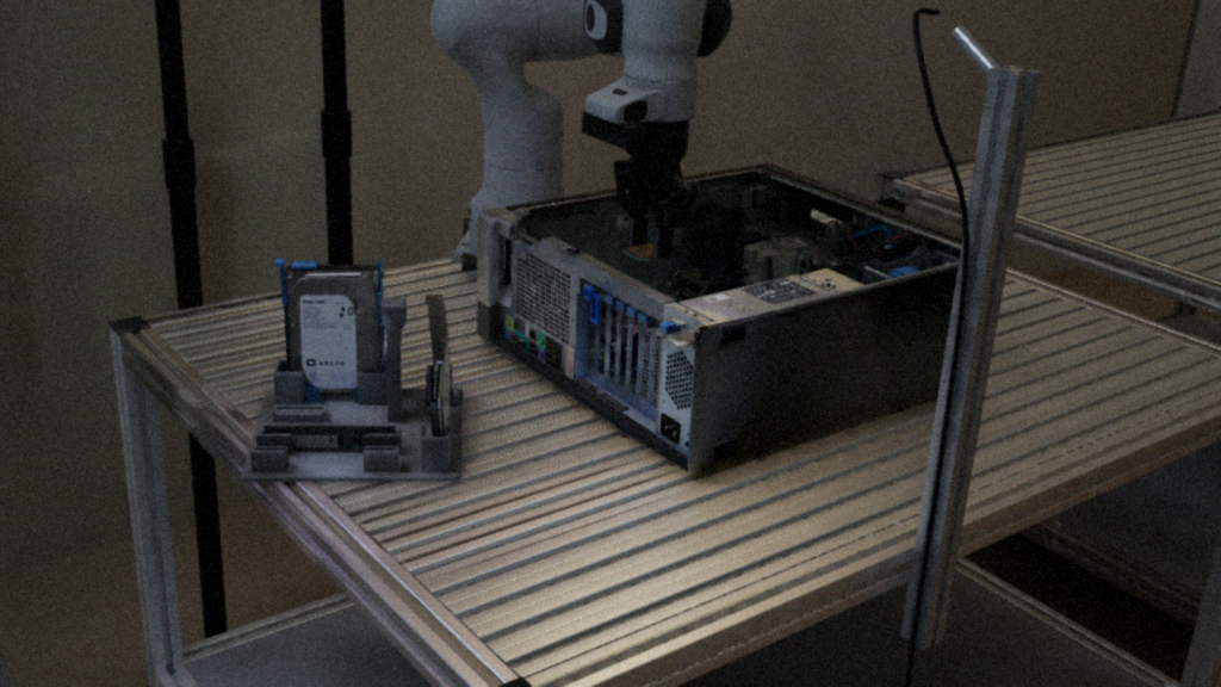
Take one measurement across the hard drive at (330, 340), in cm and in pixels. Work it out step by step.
Real span ≈ 14.7 cm
Opposite edges: (329, 265), (331, 393)
Apparent span = √((331 - 329)² + (393 - 265)²) = 128 px
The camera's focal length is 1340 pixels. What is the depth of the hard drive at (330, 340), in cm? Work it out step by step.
Distance from the camera = focal length × real span / apparent span = 1340 × 14.7 / 128 = 153.9 cm
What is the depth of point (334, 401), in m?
1.495
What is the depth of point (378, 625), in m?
1.180
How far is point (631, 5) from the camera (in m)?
1.517
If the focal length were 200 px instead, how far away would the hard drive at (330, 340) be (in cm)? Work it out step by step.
Distance from the camera = focal length × real span / apparent span = 200 × 14.7 / 128 = 23.0 cm
